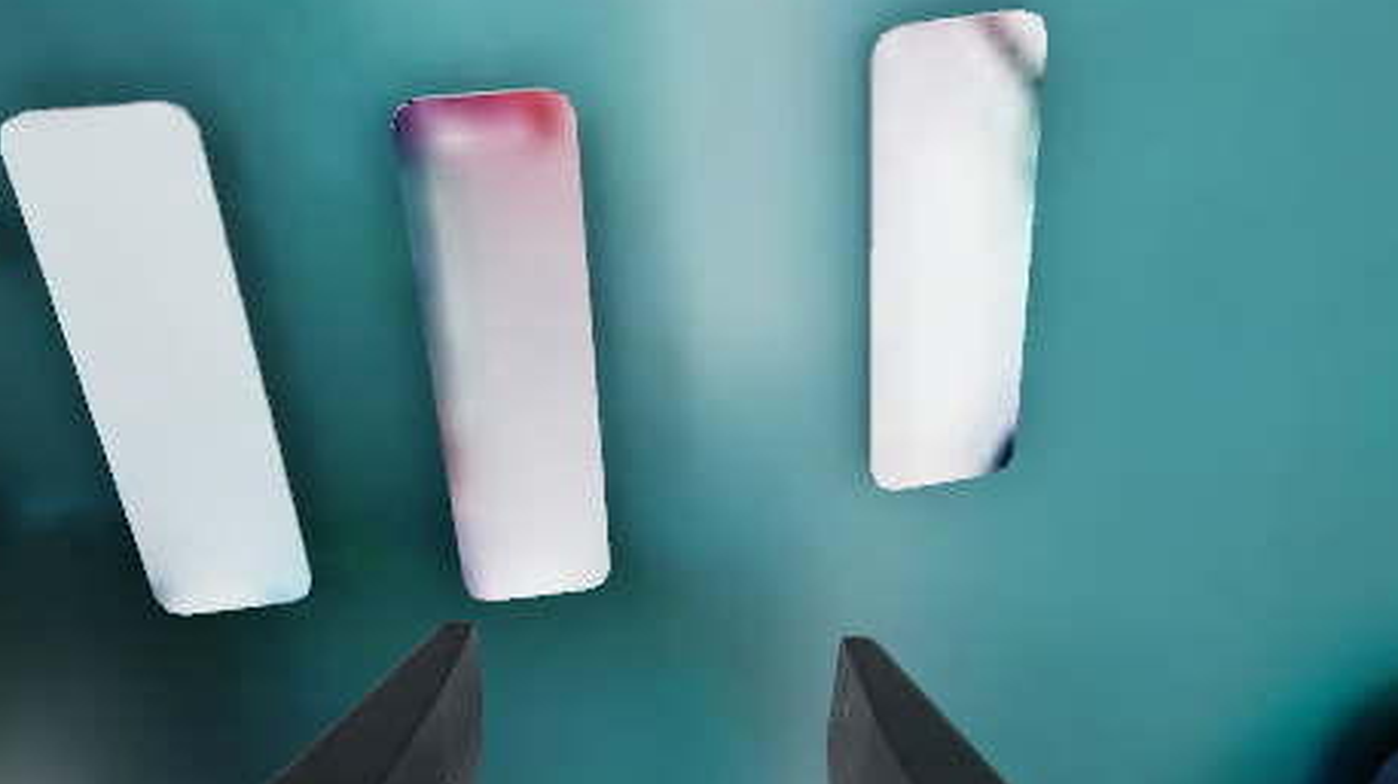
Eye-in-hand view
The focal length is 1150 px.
<question>Width across the white rectangular block near 978,71, please. Measure in centimeters.</question>
<answer>1.9 cm.</answer>
